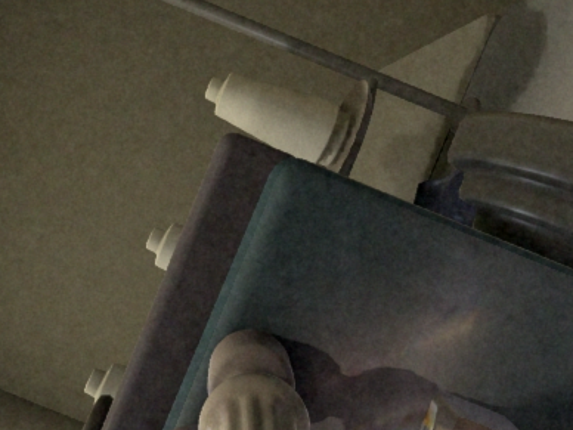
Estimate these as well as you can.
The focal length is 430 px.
Camera-to-spot at (210, 429) range?
95 mm
Work out how far the spot at (511, 170) is from the spot at (334, 421).
108 mm
How far into the scene is the spot at (306, 291), counting from the camera?
125 mm
Which one's nearer, the spot at (355, 331) or the spot at (511, 170)?
the spot at (355, 331)
Which one is closer up, the spot at (328, 183) or the spot at (479, 210)?
the spot at (328, 183)
Say how far the spot at (479, 210) is from the spot at (355, 331).
99 mm
I want to know how far the spot at (334, 421) is from the camera.
132 mm
